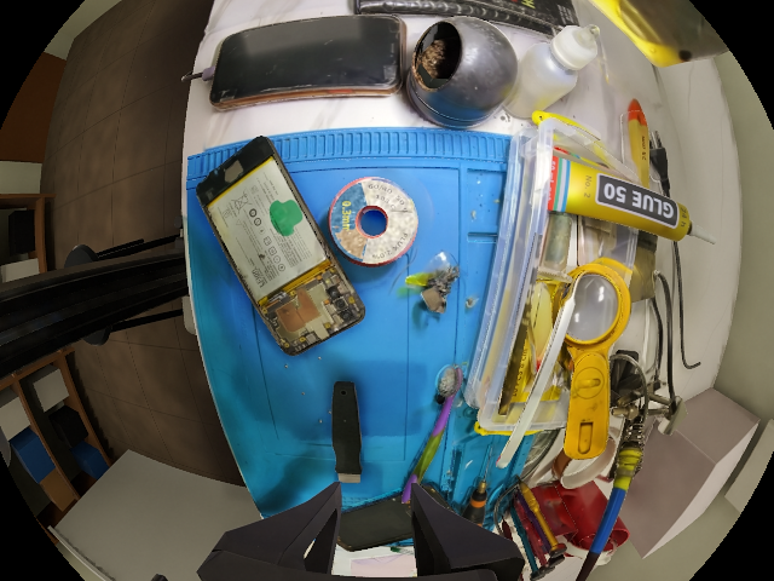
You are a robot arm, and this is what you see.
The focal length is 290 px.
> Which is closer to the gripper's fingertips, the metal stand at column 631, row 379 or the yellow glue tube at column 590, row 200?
The yellow glue tube
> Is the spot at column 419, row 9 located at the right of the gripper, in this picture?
Yep
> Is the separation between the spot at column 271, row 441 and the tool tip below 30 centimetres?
Yep
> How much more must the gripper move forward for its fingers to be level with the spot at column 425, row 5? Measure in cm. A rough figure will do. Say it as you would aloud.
Three centimetres
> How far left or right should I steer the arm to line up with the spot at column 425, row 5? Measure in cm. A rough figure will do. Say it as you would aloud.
Right four centimetres
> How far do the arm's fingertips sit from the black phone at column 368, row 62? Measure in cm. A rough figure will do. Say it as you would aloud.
Twenty-seven centimetres
